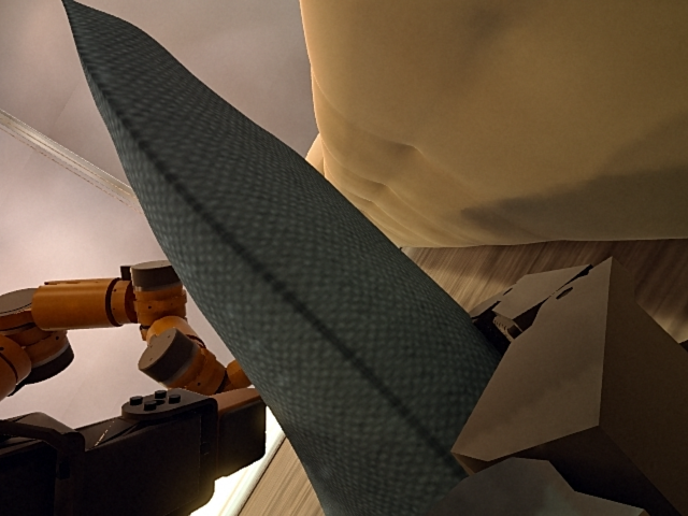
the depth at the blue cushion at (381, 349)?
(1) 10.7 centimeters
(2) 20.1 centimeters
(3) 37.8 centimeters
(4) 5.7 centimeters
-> (1) 10.7 centimeters
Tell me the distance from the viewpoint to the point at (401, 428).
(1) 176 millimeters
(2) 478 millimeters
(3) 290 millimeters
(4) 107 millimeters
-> (4) 107 millimeters
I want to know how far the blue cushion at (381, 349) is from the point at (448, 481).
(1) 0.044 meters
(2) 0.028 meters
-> (1) 0.044 meters
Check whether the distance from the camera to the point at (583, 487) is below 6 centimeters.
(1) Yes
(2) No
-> (1) Yes
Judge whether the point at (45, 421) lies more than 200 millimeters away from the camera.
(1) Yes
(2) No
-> (2) No
